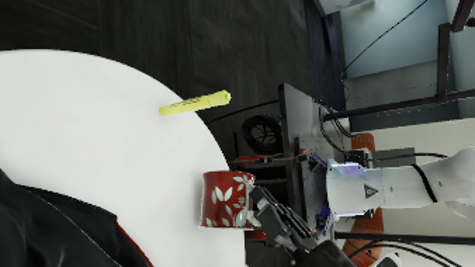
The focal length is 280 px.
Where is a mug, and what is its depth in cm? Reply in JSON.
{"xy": [219, 212], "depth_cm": 43.9}
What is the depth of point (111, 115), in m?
0.356
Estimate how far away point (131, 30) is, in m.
1.303
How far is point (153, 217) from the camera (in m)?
0.400
